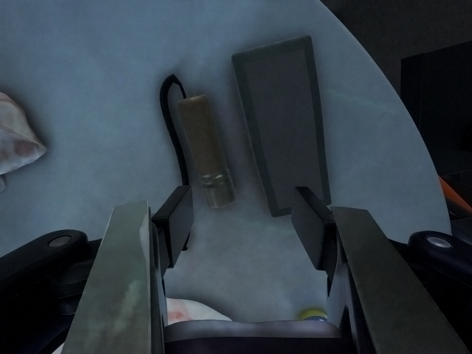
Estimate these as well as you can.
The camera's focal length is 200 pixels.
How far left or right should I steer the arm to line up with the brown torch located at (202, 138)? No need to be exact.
0.03 meters left
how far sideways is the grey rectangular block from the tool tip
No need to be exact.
0.03 meters right
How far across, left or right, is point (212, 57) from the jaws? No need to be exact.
0.02 meters left
